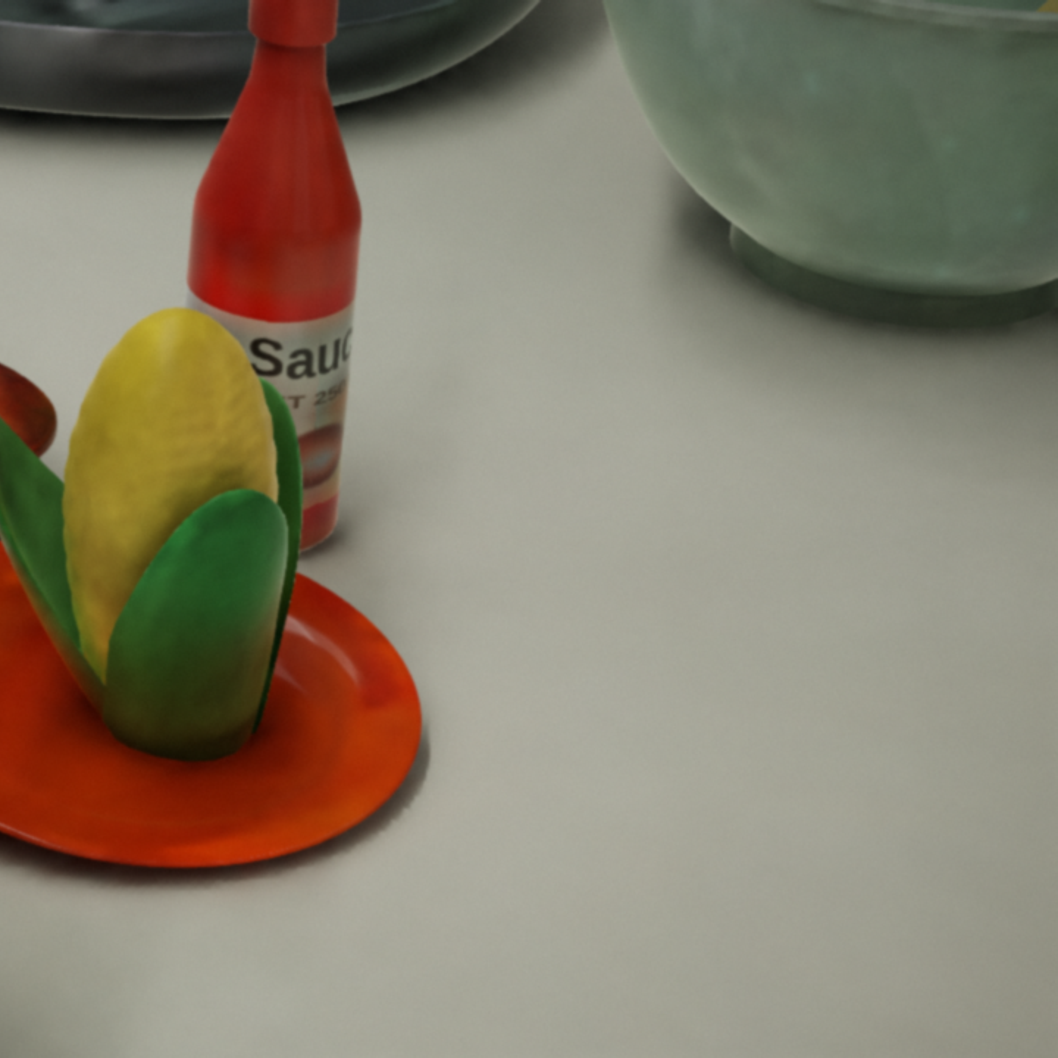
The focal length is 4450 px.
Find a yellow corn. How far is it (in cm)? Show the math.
Pixel: (108, 562)
Opposite edges: (37, 615), (302, 476)
Size in the image = √((302 − 37)² + (615 − 476)²) = 299 px
Actual size ≈ 5.2 cm
Depth = focal length × actual size / size in the image = 4450 × 5.2 / 299 = 77.4 cm
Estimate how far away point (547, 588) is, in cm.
84.7
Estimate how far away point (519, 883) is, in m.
0.752
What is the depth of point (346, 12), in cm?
110.4
